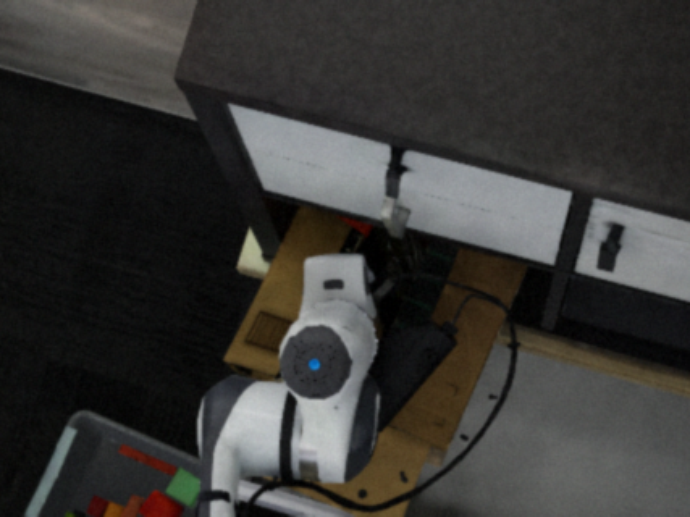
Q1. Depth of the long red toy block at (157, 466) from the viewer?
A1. 3.13 metres

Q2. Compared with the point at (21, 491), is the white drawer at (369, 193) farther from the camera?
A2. no

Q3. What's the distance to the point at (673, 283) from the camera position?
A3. 1.84 metres

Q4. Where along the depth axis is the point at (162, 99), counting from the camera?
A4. 3.30 metres

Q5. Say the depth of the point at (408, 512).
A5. 2.41 metres

